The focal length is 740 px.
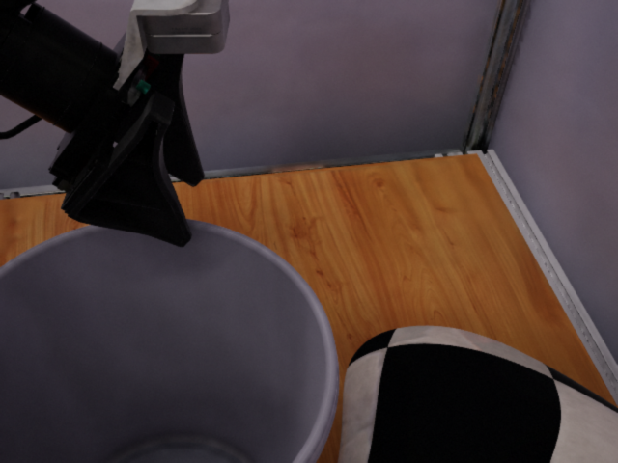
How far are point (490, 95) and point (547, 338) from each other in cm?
36.2

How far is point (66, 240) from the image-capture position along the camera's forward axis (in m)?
0.513

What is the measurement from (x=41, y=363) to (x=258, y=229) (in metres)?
0.394

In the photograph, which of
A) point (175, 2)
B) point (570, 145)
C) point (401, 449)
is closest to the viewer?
point (175, 2)

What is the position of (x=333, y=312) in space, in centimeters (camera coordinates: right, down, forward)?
(2.7, 9.0, 82.4)

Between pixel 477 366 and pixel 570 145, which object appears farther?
pixel 570 145

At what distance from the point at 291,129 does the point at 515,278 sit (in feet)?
1.206

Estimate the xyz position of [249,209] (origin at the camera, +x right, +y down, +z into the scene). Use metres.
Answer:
(-0.075, -0.027, 0.932)

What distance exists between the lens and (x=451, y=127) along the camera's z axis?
1086 mm

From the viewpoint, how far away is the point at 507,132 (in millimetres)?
1024

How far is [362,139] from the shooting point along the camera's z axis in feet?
3.502

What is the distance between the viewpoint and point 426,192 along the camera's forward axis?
0.971 metres

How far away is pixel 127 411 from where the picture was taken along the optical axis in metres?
0.662

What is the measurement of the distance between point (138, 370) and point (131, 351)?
27mm

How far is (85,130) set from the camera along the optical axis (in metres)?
0.423

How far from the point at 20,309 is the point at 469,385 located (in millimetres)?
342

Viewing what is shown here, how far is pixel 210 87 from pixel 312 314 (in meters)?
0.542

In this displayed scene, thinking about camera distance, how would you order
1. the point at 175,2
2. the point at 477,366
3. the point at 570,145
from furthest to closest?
the point at 570,145 → the point at 477,366 → the point at 175,2

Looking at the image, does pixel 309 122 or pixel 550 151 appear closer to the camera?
pixel 550 151

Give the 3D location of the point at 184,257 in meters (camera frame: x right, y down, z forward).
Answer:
(-0.092, 0.019, 0.549)

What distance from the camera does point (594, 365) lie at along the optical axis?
792 mm

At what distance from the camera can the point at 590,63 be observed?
80.9 centimetres

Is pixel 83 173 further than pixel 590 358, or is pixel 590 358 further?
pixel 590 358
